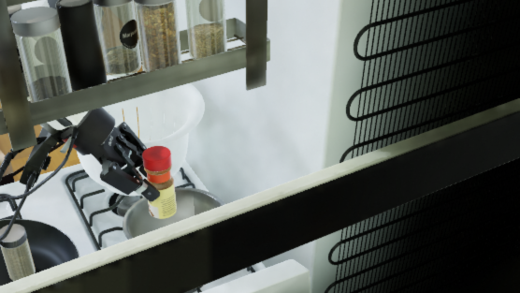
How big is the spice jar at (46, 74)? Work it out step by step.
Actual span ≈ 6.2 cm
Edge pixels: (38, 36), (52, 97)
Span in the image = √((52 − 38)² + (97 − 36)²) = 63 px
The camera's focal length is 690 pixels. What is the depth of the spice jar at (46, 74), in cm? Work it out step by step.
Distance = focal length × actual span / span in the image = 690 × 6.2 / 63 = 67.9 cm
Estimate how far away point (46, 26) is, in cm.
64.4
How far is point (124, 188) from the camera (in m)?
1.029
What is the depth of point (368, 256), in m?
1.216
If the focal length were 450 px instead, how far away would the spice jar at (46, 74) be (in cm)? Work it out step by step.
Distance = focal length × actual span / span in the image = 450 × 6.2 / 63 = 44.3 cm
